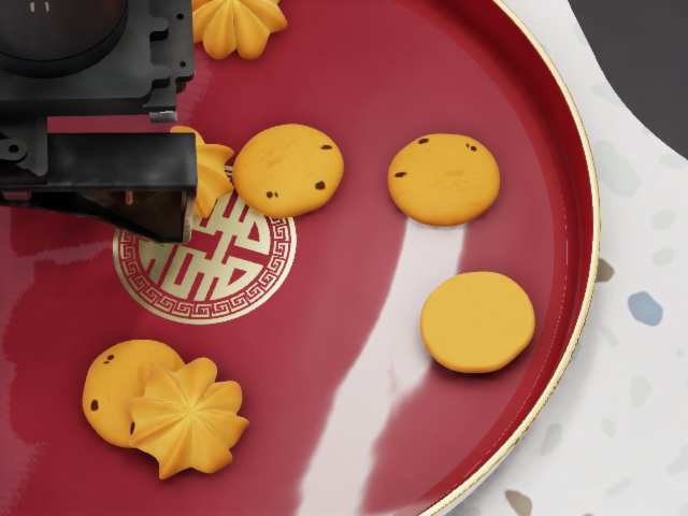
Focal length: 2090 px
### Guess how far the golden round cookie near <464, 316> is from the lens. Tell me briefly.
776 millimeters or so.

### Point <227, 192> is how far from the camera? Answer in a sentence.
That's 816 millimeters.

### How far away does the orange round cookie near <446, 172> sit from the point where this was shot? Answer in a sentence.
Its depth is about 807 millimeters.

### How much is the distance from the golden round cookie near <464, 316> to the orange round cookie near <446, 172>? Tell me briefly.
Best guess: 63 millimeters.

